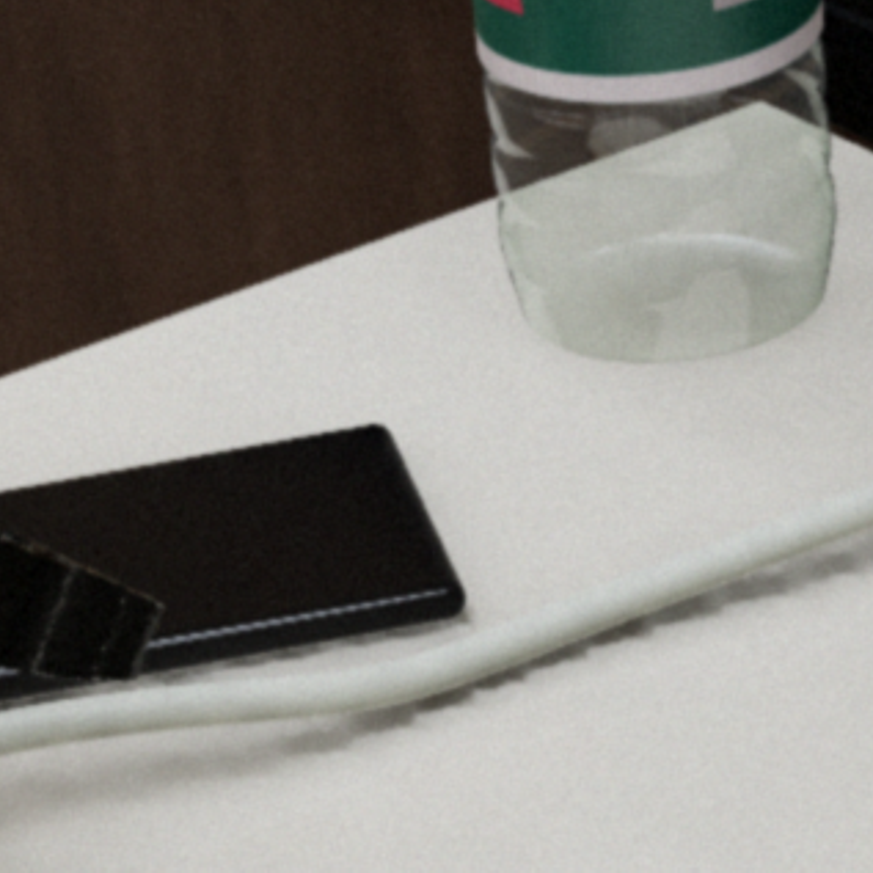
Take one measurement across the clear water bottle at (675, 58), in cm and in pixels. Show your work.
Real size ≈ 6.7 cm
Opposite edges: (485, 73), (822, 47)
Apparent size = √((822 - 485)² + (73 - 47)²) = 338 px
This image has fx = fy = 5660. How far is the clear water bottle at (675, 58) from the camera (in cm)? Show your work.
Depth = focal length · real size / apparent size = 5660 · 6.7 / 338 = 112.2 cm
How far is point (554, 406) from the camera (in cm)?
112.2
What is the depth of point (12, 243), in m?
1.791
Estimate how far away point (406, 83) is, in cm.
153.3
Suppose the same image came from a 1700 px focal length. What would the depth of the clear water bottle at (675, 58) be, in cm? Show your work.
Depth = focal length · real size / apparent size = 1700 · 6.7 / 338 = 33.7 cm
